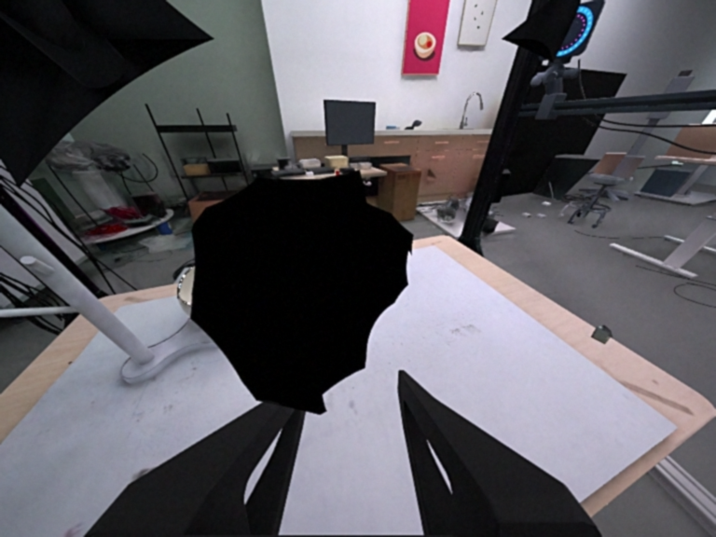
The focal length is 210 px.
Operator: Taking depth into account, what's the distance between the white peg stand seen at x=187, y=337 and the point at x=340, y=463?
Robot: 31.7 centimetres
Operator: Taking depth into account, what's the distance between the point at x=578, y=404 and the point at x=51, y=374?
Robot: 79.8 centimetres
Operator: Taking depth into account, what's the distance between the point at x=425, y=272 and the point at x=602, y=383?
Robot: 33.3 centimetres
Operator: Taking depth into account, what's the distance between the point at x=430, y=296 and the point at x=492, y=180?
Robot: 100.2 centimetres
Operator: distance from camera to the white peg stand seen at x=187, y=337?
Robot: 36.0 centimetres
Operator: What's the distance to the point at x=425, y=272 from the camera position?
Robot: 53.4 centimetres
Operator: Depth of the point at x=51, y=374 from the viewer?
Robot: 34.1 centimetres
Operator: How do the point at x=492, y=180 and the point at x=340, y=463 compare, which is closer to the camera?
Robot: the point at x=340, y=463
